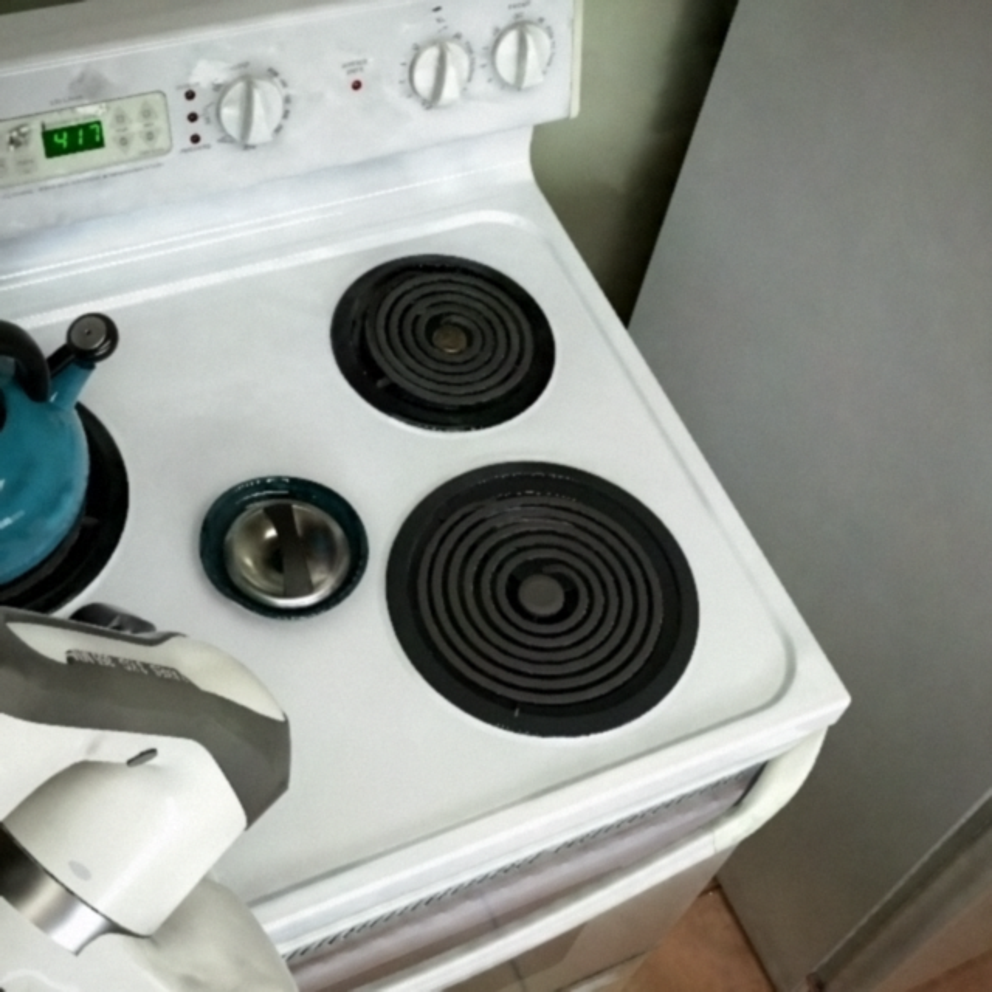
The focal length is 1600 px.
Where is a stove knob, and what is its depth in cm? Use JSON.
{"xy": [245, 96], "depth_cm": 121.3}
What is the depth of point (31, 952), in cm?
66.3
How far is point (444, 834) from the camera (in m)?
1.11
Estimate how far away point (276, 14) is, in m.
1.20
